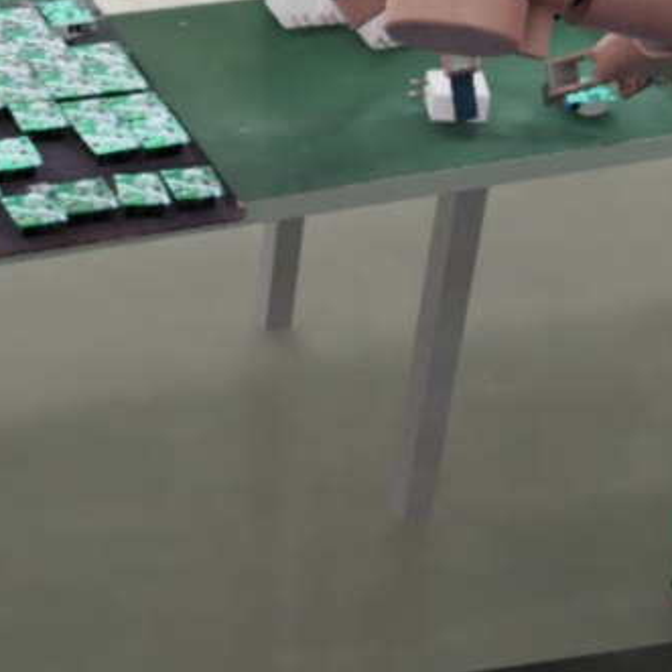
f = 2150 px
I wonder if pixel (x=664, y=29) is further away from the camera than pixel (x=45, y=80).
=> No.
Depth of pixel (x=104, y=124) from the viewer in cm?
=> Estimated at 187cm.
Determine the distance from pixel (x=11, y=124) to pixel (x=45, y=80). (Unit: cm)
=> About 6cm, straight-line.
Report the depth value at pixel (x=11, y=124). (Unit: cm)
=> The depth is 189cm.
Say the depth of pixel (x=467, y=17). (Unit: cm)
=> It's about 126cm away.
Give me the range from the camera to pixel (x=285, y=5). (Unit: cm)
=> Approximately 209cm.
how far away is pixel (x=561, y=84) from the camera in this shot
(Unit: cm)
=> 193cm from the camera.
